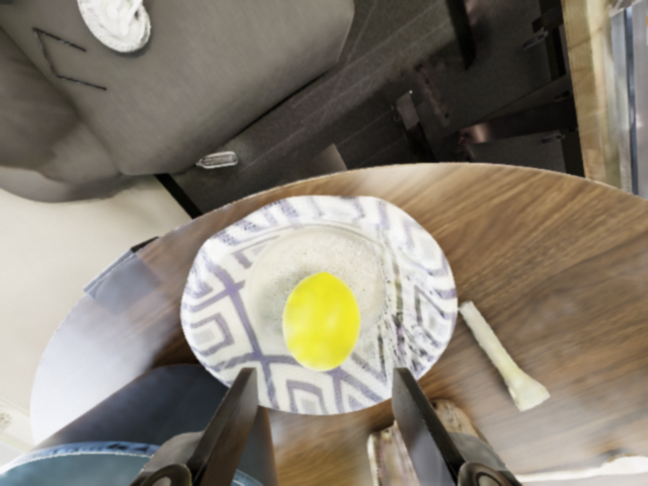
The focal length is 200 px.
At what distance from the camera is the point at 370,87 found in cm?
99.2

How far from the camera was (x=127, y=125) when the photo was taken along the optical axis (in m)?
0.661

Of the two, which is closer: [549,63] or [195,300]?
[195,300]

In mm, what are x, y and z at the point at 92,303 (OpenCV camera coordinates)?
(-165, 43, 144)

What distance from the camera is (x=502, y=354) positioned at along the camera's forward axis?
0.165 meters

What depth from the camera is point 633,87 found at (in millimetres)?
303

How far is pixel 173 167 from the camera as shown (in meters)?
0.897

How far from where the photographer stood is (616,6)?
10.84 inches

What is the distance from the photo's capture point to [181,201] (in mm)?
1267

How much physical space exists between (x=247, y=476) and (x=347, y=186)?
0.562ft

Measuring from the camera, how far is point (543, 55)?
0.968 meters

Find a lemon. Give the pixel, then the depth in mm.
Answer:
(327, 301), 101 mm

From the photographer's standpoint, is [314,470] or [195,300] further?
[314,470]

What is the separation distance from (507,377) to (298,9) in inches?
35.77

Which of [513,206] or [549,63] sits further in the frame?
[549,63]

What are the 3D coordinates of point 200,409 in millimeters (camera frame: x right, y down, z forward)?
(-78, 105, 127)

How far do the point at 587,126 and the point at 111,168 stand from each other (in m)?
1.236

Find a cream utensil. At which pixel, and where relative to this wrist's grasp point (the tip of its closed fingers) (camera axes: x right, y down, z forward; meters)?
[518,384], offset (0.164, 0.055, 0.074)

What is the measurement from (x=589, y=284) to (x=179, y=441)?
25.4cm
